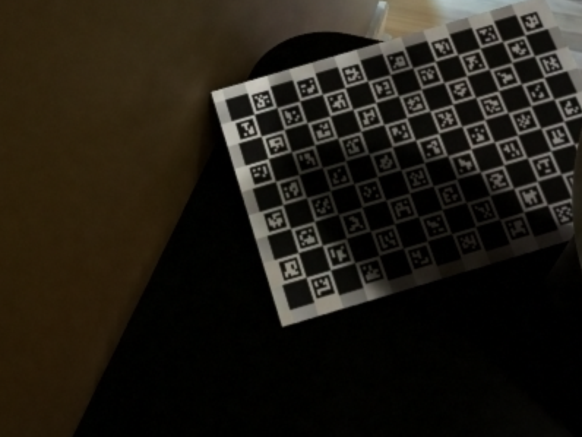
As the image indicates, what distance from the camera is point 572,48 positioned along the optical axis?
1429 millimetres

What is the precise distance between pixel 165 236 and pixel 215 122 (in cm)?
11.4

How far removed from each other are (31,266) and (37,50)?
0.380ft

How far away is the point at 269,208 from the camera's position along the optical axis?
410 mm

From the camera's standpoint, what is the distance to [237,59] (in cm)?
46.2

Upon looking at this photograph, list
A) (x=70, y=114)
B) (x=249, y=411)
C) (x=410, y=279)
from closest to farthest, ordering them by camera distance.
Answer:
(x=70, y=114), (x=249, y=411), (x=410, y=279)

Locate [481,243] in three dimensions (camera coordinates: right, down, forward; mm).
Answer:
(146, 18, 421)

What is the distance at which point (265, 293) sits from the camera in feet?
1.370

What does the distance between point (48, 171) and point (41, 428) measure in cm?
18.7

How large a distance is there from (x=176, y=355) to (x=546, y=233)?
0.303 meters

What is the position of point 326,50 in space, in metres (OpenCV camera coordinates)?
(0.036, -0.173, 0.518)

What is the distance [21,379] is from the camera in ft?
0.946

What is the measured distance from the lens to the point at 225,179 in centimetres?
46.0

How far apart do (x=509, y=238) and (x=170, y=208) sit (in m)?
0.271

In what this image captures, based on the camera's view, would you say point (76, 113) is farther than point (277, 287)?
No

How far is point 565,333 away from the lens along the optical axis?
316 millimetres

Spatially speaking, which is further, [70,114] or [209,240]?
[209,240]

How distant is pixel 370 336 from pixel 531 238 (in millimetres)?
147

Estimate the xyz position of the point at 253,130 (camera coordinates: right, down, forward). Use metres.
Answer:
(-0.032, -0.073, 0.416)

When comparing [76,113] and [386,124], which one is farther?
[386,124]

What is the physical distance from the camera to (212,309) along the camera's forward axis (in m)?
0.412

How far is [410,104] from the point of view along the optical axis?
1.410 ft

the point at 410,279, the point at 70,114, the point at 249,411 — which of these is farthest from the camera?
the point at 410,279
